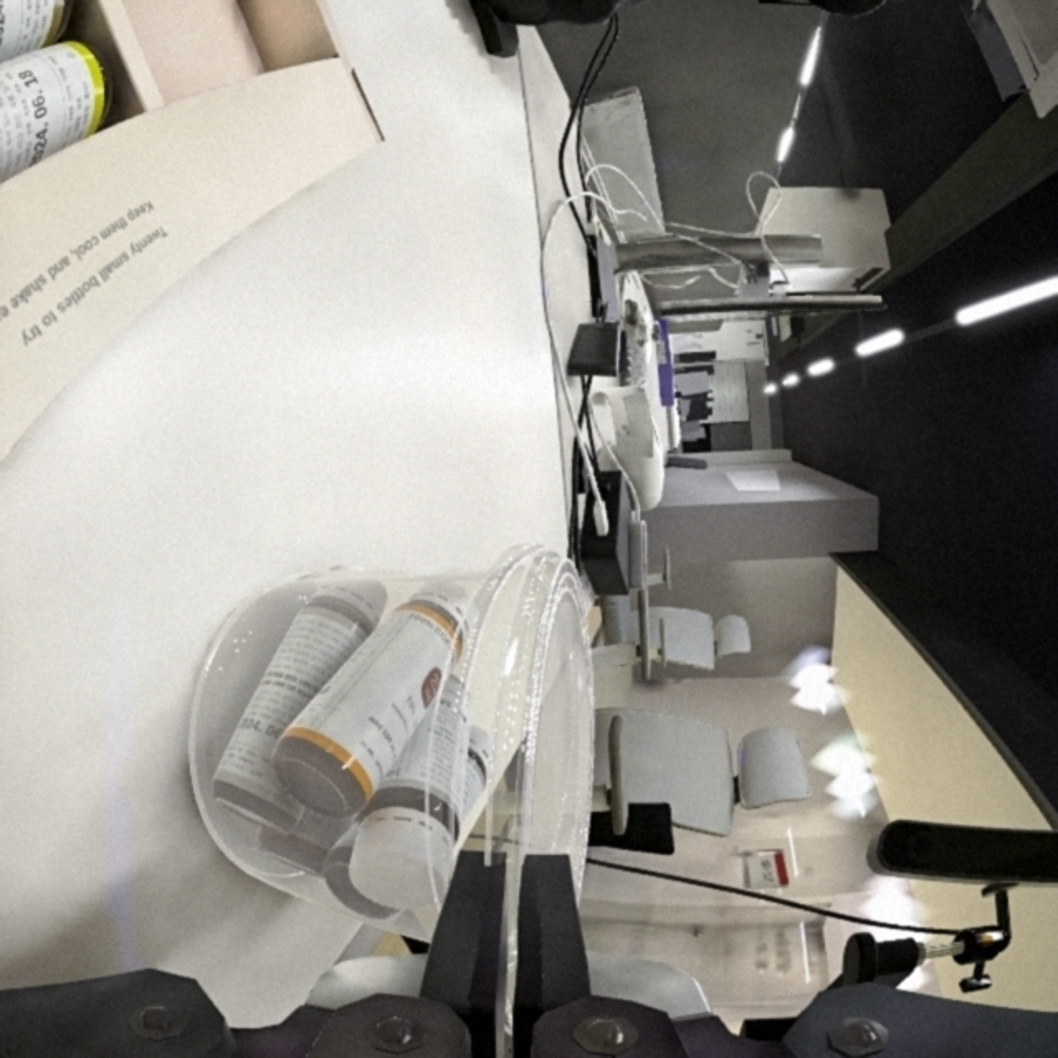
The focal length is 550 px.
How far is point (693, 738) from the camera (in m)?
1.561
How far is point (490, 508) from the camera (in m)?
0.320
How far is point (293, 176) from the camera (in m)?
0.110
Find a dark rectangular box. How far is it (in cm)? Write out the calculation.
Location: (604, 344)
Opposite edges: (570, 349), (619, 349)
Apparent size = 619 - 570 = 49 px
True size ≈ 5.2 cm
Distance = focal length · true size / apparent size = 550 · 5.2 / 49 = 58.4 cm
